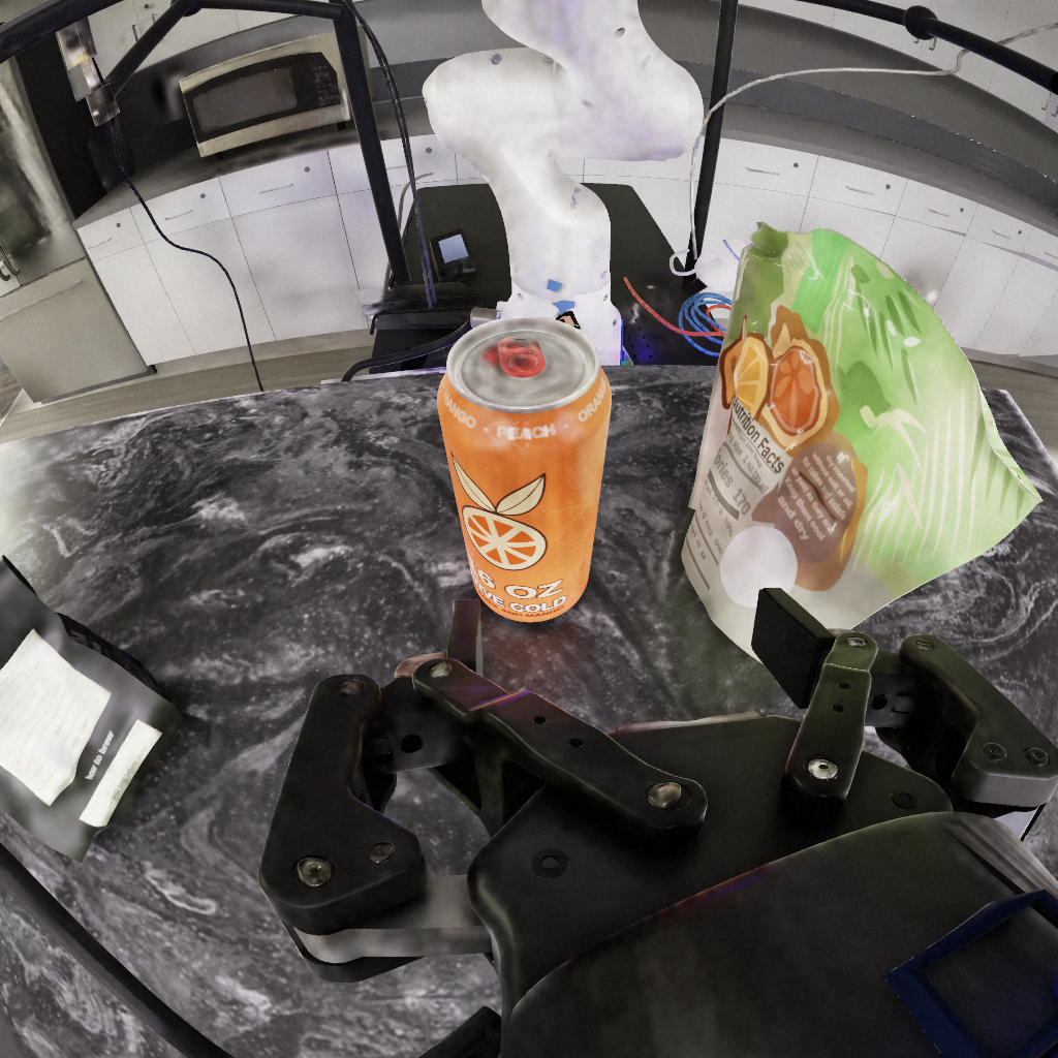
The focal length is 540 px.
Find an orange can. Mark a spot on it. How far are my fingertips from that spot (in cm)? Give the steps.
Where the fingertips would meet: at (618, 606), depth ≈ 17.1 cm
Orange can: at (527, 561), depth ≈ 23.7 cm
Ahead = object depth - fingertip depth = 23.7 - 17.1 = 6.6 cm
Right of the fingertips ≈ -2.9 cm
Down from the fingertips ≈ -1.1 cm
Straight-line distance = sqrt(ahead^2 + right^2 + down^2) = sqrt(6.6^2 + (-2.9)^2 + (-1.1)^2) = 7.3 cm
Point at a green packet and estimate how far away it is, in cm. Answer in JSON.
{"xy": [811, 501], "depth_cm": 20.7}
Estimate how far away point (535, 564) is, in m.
0.239
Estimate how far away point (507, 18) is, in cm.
25.7
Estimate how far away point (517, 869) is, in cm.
6.5
